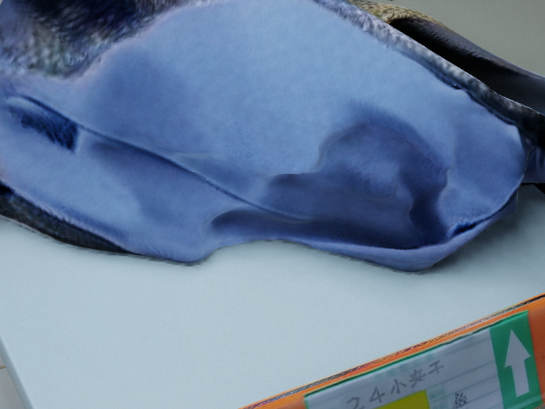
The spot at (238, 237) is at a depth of 19.0 in.
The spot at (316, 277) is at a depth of 18.6 in.
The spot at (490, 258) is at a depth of 19.0 in.
